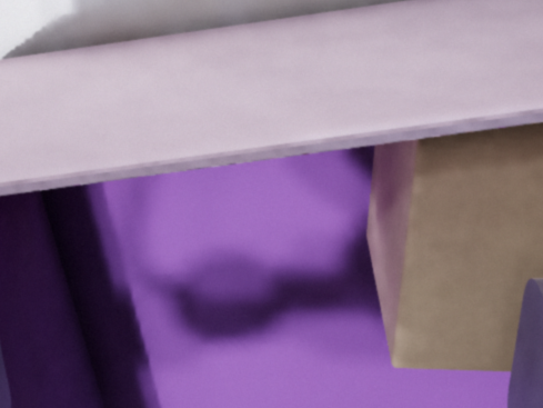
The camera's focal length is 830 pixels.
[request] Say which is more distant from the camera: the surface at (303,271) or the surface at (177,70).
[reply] The surface at (303,271).
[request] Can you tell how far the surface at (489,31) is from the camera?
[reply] ~13.4 cm.
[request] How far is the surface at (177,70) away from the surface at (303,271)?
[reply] ~6.5 cm.
